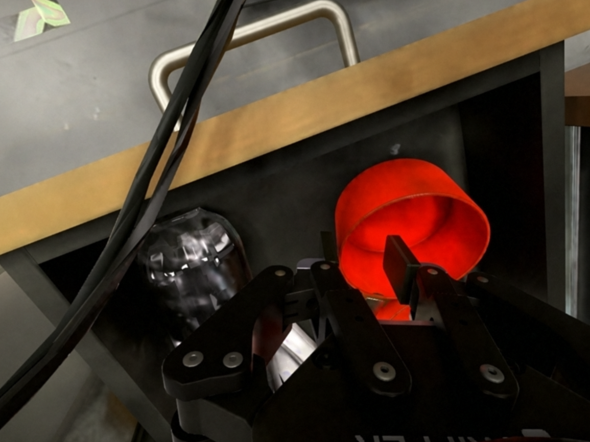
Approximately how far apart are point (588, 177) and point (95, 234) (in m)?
0.320

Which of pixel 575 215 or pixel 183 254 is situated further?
pixel 575 215

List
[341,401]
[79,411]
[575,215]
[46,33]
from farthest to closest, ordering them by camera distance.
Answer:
[46,33] > [575,215] > [79,411] > [341,401]

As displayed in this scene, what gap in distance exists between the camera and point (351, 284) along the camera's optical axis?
0.641ft

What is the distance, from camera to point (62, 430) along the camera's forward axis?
0.650 feet

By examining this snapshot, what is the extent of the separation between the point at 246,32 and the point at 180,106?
0.074 meters

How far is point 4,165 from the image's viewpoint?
829mm

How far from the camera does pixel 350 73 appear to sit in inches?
4.28

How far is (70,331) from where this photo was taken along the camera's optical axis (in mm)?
73

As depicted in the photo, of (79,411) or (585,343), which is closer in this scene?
(585,343)

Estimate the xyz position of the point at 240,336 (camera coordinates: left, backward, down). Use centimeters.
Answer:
(1.5, -8.6, 3.2)

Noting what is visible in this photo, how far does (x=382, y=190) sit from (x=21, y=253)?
174 millimetres

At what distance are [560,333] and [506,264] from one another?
0.509 ft

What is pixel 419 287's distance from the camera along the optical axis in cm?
12.0

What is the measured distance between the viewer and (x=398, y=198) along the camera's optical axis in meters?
0.152

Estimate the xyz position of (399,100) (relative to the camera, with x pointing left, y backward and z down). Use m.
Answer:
(-0.041, -0.114, -0.048)

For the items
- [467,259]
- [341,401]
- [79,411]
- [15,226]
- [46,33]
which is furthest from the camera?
[46,33]

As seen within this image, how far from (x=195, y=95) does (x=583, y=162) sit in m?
0.274

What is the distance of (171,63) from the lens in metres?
0.138

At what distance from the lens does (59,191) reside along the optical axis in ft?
0.364

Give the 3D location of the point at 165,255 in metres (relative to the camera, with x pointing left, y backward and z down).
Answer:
(0.082, -0.196, 0.022)

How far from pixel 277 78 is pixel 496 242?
76.6 cm

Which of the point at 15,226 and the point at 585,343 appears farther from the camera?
the point at 15,226
